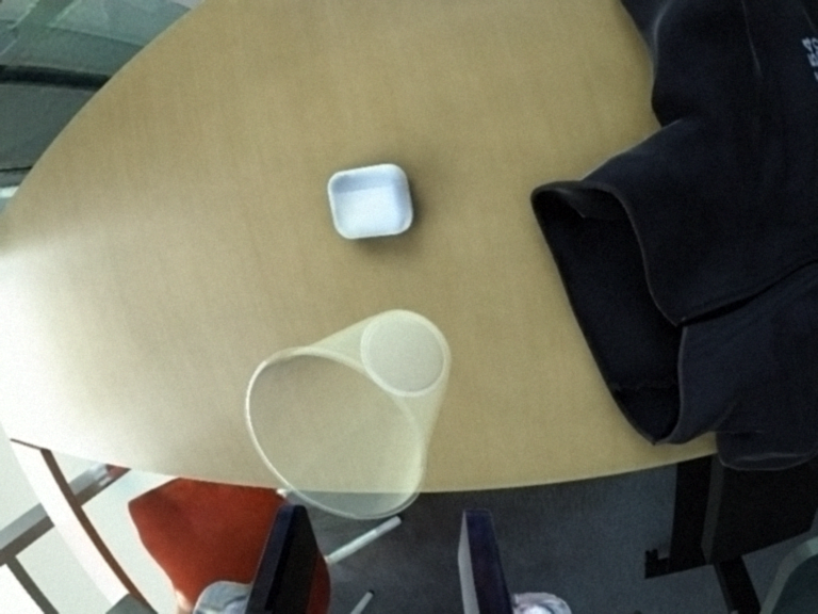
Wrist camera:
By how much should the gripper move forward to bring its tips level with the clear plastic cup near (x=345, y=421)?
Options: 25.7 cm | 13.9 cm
13.9 cm
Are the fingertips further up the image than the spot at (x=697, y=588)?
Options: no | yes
yes
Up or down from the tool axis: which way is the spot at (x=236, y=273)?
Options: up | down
up
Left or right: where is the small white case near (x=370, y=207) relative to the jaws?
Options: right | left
left
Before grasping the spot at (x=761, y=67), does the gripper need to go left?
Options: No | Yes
No
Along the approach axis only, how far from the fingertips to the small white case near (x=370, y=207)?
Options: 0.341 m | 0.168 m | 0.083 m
0.168 m
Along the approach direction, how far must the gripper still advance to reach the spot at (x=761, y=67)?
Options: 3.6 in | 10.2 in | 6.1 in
3.6 in
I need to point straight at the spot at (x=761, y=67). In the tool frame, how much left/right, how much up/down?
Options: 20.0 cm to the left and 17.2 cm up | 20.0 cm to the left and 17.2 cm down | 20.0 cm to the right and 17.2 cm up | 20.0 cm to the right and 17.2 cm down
20.0 cm to the right and 17.2 cm up
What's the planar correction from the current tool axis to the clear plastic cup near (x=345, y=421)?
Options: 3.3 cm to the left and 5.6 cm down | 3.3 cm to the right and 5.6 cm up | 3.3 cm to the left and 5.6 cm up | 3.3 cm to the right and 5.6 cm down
3.3 cm to the left and 5.6 cm down
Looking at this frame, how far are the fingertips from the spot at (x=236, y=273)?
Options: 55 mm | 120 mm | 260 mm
260 mm
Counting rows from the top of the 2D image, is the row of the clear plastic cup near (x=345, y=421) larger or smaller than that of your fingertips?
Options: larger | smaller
smaller
